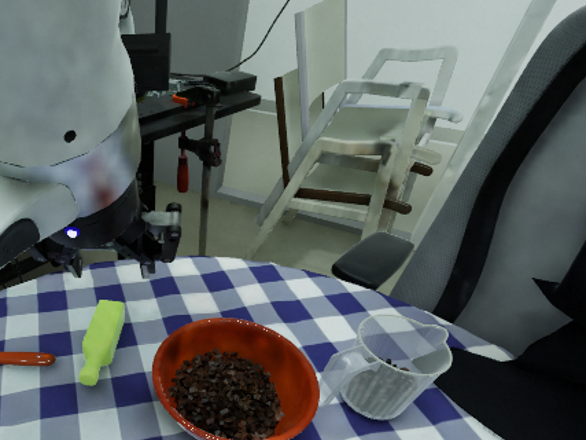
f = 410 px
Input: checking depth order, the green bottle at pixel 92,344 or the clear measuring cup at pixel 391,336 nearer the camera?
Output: Of the green bottle at pixel 92,344 and the clear measuring cup at pixel 391,336, the camera is closer to the green bottle.
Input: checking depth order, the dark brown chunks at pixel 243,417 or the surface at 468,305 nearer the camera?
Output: Of the dark brown chunks at pixel 243,417 and the surface at 468,305, the camera is closer to the dark brown chunks at pixel 243,417.
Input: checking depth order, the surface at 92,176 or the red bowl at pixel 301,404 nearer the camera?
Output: Of the surface at 92,176 and the red bowl at pixel 301,404, the camera is closer to the surface at 92,176.
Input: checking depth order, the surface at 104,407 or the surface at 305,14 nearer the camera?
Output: Of the surface at 104,407 and the surface at 305,14, the camera is closer to the surface at 104,407.
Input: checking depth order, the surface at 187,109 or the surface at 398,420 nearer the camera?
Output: Of the surface at 187,109 and the surface at 398,420, the camera is closer to the surface at 398,420.
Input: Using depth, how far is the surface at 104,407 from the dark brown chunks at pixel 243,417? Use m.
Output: A straight line from the surface at 104,407 to the dark brown chunks at pixel 243,417 would be 0.146 m long.
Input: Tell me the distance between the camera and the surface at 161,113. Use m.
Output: The estimated depth of the surface at 161,113 from the camera is 0.751 m.
